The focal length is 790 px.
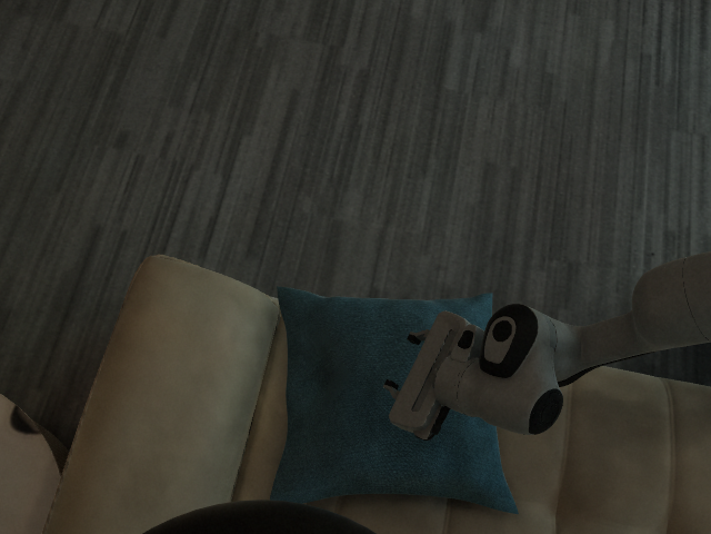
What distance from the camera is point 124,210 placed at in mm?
2108

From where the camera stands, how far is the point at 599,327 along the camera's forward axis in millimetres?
1164

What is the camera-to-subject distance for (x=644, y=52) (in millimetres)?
2395

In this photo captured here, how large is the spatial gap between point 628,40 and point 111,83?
5.086ft

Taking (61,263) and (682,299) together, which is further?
(61,263)

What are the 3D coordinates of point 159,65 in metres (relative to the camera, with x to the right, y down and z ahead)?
(-0.577, -0.593, 2.309)

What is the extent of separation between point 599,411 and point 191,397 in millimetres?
772

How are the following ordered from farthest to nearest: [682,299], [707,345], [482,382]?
[707,345] → [482,382] → [682,299]

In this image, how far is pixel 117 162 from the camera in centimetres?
216.7

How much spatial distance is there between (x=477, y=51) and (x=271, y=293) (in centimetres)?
98.2

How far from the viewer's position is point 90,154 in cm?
217.6

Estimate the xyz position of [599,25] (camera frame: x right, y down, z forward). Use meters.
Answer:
(0.747, -0.741, 2.433)

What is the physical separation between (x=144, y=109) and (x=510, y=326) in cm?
148.9

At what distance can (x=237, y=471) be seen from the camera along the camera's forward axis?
143.4cm

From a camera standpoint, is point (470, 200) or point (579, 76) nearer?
point (470, 200)

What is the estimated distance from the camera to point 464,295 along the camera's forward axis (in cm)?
204.6

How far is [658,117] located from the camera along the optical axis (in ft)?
7.544

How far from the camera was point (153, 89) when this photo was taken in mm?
2272

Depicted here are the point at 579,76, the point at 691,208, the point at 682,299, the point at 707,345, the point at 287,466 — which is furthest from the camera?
the point at 579,76

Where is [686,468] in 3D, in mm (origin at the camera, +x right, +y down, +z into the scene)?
(615, 375, 1480)

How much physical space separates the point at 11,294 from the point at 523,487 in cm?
134.7

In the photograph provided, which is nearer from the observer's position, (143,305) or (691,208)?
(143,305)

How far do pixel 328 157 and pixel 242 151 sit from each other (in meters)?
0.240
